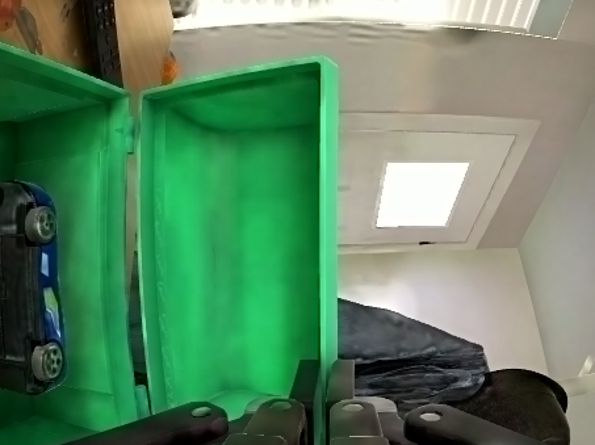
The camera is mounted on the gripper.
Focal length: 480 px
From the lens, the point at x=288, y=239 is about 19.1 centimetres away.
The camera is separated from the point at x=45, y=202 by 13.7 centimetres.
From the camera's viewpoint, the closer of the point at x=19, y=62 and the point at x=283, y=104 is the point at x=19, y=62.
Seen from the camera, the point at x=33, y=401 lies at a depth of 18.9 centimetres.
